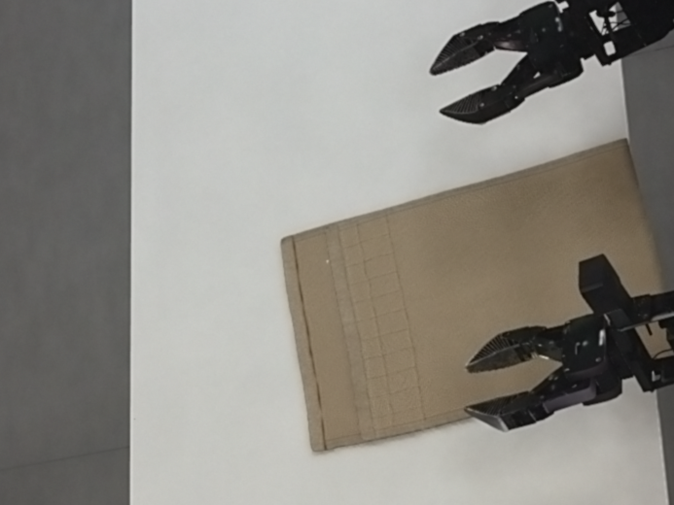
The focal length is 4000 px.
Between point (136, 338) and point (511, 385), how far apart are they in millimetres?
468

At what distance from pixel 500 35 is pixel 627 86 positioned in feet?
4.042

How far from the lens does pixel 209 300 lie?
461.1 centimetres

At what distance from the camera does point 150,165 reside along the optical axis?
15.668ft

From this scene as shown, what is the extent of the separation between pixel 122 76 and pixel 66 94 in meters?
0.089

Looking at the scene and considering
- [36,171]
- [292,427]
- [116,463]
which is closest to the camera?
[292,427]

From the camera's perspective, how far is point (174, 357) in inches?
179.85

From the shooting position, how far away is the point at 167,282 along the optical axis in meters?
4.647

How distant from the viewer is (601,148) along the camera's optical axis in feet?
15.069

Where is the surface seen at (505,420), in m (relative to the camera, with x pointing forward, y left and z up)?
(4.188, -0.176, -0.176)

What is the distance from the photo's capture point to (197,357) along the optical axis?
455.9 centimetres

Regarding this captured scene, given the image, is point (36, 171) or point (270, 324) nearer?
point (270, 324)

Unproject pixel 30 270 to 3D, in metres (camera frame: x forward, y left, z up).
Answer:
(5.830, 0.446, -0.026)

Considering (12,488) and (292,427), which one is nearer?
(292,427)

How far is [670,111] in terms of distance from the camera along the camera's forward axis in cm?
568.5

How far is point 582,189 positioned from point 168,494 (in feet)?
1.936

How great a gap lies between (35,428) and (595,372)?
1.632 meters

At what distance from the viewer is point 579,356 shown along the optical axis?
4.174 metres

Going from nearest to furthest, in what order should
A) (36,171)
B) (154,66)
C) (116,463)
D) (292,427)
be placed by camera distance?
1. (292,427)
2. (154,66)
3. (116,463)
4. (36,171)

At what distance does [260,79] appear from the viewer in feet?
15.816

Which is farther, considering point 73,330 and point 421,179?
point 73,330

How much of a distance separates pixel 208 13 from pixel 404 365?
661 mm

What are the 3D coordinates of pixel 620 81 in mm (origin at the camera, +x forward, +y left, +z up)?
(4663, -331, 200)
